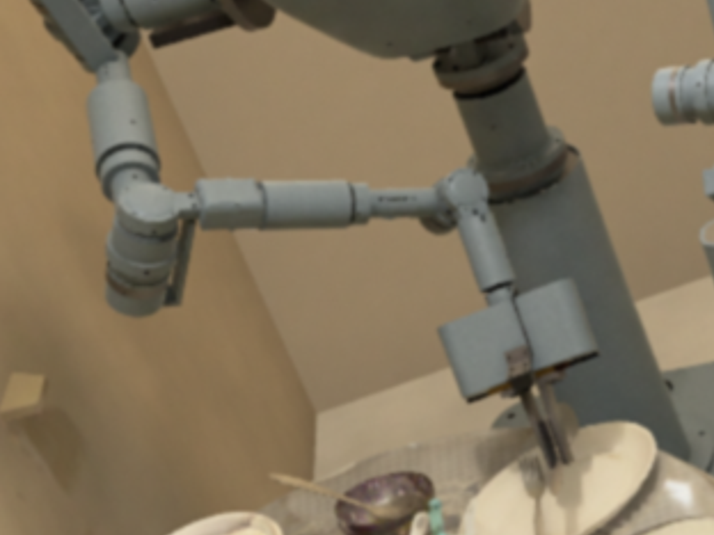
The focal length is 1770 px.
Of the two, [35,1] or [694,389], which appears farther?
[694,389]

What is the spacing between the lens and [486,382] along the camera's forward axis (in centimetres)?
190.7

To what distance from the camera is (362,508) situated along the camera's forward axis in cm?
201.2

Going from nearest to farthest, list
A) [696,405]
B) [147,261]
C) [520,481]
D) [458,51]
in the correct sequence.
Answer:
[147,261] → [520,481] → [458,51] → [696,405]

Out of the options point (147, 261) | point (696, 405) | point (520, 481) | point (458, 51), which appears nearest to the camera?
point (147, 261)

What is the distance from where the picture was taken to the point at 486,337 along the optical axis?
1.909 m

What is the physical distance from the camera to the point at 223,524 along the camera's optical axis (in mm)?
2038

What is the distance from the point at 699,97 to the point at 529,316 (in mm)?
439

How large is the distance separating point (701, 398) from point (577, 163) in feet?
1.732

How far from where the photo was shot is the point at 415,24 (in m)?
2.068

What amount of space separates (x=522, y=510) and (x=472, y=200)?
1.145ft

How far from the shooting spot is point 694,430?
2575mm

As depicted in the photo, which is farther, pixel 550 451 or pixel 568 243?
pixel 568 243

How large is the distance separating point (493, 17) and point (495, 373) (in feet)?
1.464

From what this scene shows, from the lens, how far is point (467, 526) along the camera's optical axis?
183.3 centimetres

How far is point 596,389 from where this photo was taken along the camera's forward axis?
241.0 cm

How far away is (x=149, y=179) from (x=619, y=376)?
2.523ft

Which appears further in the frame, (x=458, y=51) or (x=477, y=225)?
(x=458, y=51)

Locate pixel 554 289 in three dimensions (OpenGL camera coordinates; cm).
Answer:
(21.1, -2.3, -188.8)

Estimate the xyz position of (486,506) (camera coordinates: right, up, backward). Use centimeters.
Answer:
(14.4, -26.7, -197.1)

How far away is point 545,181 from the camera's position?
230.3cm

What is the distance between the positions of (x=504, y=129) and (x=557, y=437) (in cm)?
53.0

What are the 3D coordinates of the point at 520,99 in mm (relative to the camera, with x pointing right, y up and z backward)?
(209, 215, -2269)
